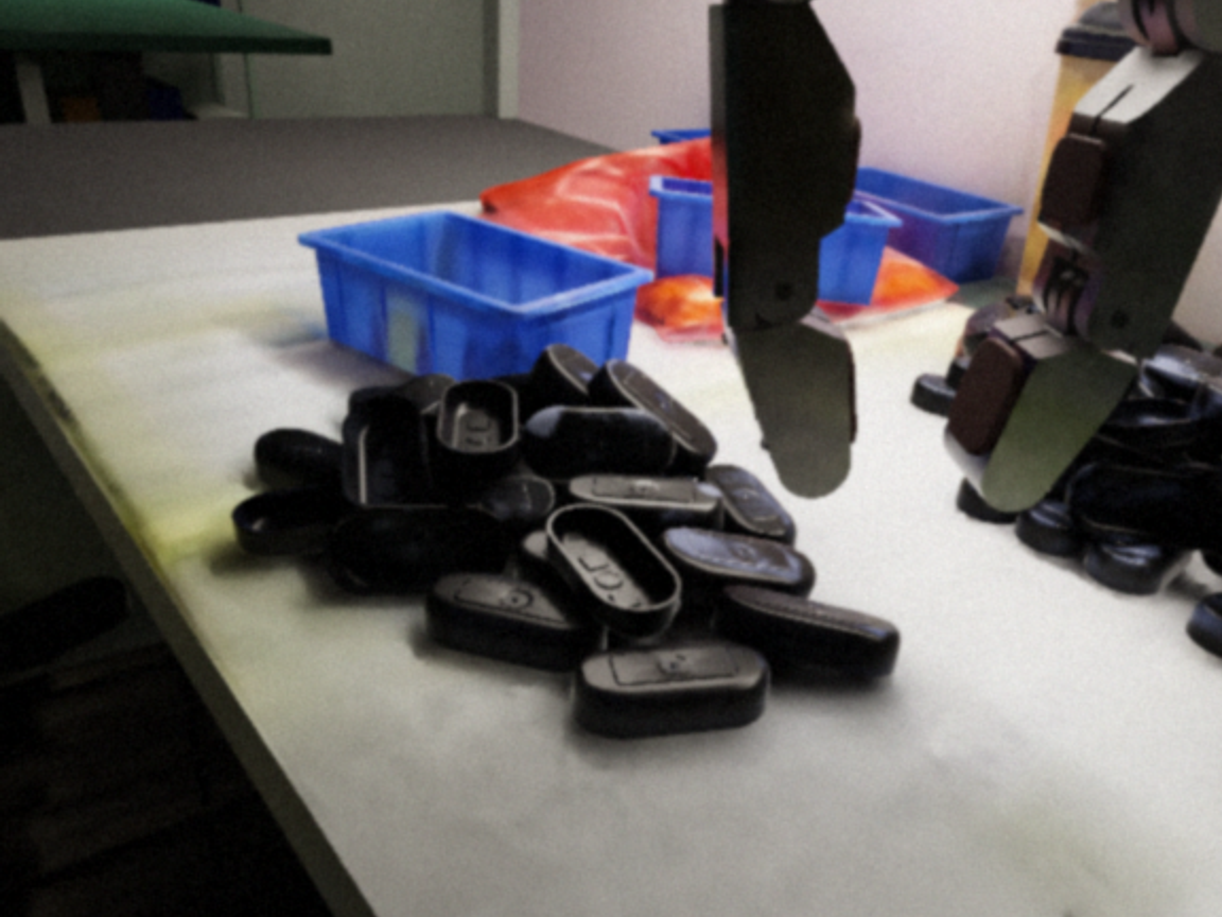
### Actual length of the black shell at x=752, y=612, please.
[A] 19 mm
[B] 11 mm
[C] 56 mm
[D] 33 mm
[C] 56 mm

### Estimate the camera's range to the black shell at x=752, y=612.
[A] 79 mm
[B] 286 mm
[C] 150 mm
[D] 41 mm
[B] 286 mm

